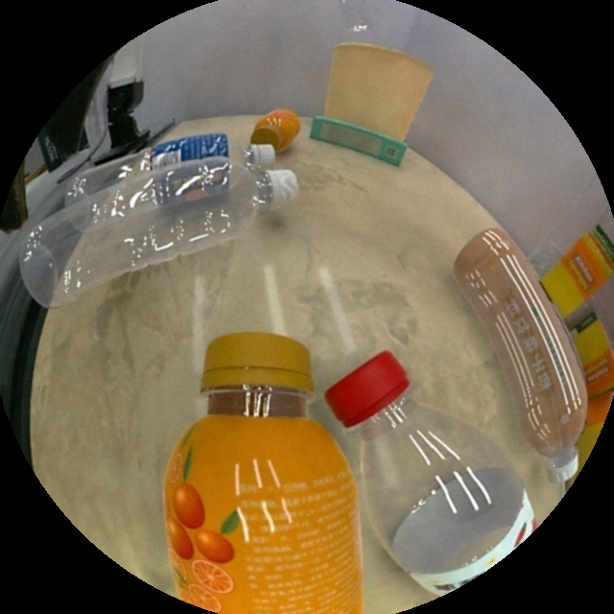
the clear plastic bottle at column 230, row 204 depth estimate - 11.3 centimeters.
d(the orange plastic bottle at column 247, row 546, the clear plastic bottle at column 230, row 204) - 14.3 centimeters.
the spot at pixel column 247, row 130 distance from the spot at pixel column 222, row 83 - 33.8 centimeters.
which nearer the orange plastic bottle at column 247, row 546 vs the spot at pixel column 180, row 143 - The orange plastic bottle at column 247, row 546.
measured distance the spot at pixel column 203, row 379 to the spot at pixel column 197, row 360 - 5.1 centimeters.
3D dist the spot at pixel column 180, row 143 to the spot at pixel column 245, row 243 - 11.1 centimeters.
